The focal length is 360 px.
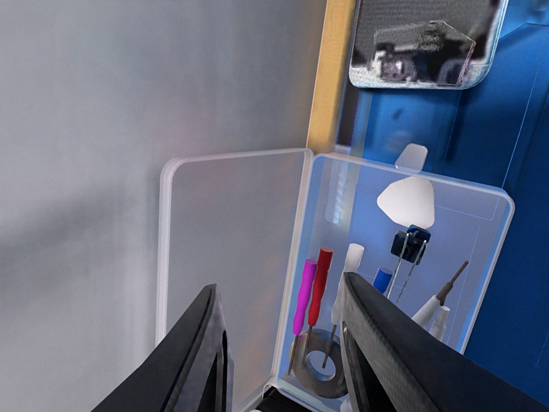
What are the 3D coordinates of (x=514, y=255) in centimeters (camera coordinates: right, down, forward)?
(12.7, 2.6, 18.9)

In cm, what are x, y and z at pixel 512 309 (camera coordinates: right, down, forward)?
(12.9, 5.6, 19.4)

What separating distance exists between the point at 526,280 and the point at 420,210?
0.212ft

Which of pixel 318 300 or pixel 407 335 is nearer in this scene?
pixel 407 335

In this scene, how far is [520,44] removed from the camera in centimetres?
17.0

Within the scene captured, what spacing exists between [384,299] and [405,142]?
14.7 centimetres

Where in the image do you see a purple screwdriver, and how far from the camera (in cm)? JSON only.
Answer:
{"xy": [309, 276], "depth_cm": 23.2}

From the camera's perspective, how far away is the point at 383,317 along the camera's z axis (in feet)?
0.230

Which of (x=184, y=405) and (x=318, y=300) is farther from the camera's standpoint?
(x=318, y=300)

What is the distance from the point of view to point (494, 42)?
0.123 m

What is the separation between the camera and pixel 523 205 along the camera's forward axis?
0.182 m

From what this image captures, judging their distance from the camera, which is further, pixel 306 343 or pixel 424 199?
pixel 306 343

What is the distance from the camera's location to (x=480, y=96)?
0.182m

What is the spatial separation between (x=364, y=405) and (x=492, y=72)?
17.1cm

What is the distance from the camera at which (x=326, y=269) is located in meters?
0.226

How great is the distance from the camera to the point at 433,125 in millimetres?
195

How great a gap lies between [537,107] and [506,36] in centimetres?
3.7

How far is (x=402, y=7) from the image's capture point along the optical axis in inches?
6.02

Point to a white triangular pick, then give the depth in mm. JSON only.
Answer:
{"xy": [412, 192], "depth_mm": 197}
